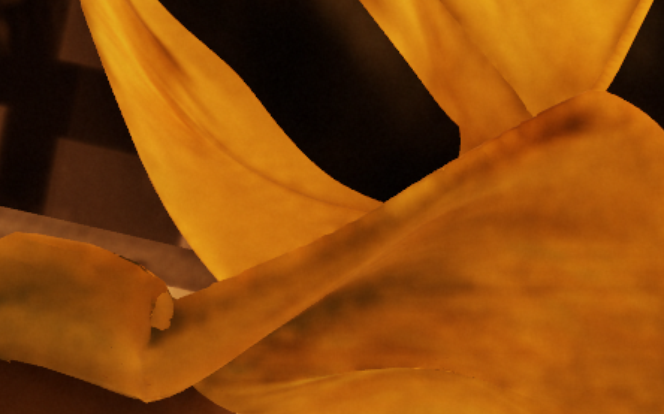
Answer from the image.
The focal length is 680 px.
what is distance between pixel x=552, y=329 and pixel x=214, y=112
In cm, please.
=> approx 5.7 centimetres
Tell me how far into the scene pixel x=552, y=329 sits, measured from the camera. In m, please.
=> 0.085 metres from the camera.
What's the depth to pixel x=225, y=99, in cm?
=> Approximately 10.2 centimetres.
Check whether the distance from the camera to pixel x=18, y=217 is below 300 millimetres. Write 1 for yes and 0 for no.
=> 1
